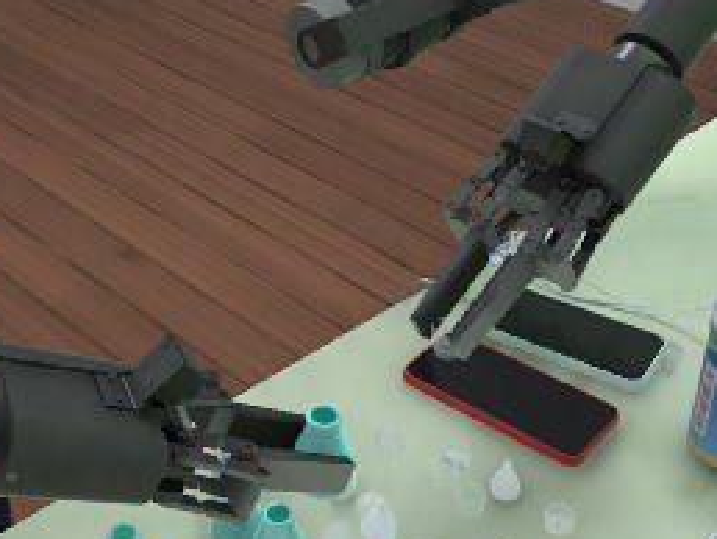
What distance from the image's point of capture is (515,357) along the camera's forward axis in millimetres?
1001

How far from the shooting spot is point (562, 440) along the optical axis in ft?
2.975

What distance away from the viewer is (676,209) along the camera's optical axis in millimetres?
1205

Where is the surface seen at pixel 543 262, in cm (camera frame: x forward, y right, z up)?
(69.7, 10.4, 0.4)

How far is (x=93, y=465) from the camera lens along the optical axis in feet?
1.935

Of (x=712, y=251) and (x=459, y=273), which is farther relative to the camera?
(x=712, y=251)

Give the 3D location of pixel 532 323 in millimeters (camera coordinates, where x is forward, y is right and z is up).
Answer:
(1024, 143, -44)

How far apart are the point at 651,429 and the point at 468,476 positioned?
0.153 meters

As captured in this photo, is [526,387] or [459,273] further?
[526,387]

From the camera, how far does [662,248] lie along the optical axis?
45.09 inches

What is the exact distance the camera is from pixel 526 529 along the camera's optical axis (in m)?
0.846

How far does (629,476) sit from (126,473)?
425mm

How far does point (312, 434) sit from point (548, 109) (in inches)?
9.46

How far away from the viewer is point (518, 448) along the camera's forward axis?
911mm

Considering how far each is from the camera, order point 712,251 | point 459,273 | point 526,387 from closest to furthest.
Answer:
point 459,273, point 526,387, point 712,251

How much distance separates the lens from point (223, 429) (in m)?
0.693

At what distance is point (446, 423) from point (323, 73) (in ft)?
0.982
